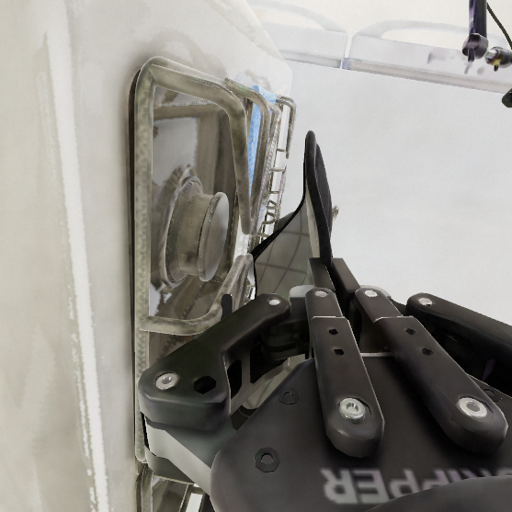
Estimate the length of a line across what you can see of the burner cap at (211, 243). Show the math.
Actual span ≈ 6.3 cm
Edges: (204, 281), (221, 192)
Apparent span = √((221 − 204)² + (281 − 192)²) = 91 px
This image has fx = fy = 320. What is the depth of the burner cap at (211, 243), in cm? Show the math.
Distance from the camera = focal length × actual span / apparent span = 320 × 6.3 / 91 = 22.2 cm
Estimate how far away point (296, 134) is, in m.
0.793
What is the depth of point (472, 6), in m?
0.586
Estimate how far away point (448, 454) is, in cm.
6.5
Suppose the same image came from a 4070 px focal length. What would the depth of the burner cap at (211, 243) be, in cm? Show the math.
Distance from the camera = focal length × actual span / apparent span = 4070 × 6.3 / 91 = 281.8 cm
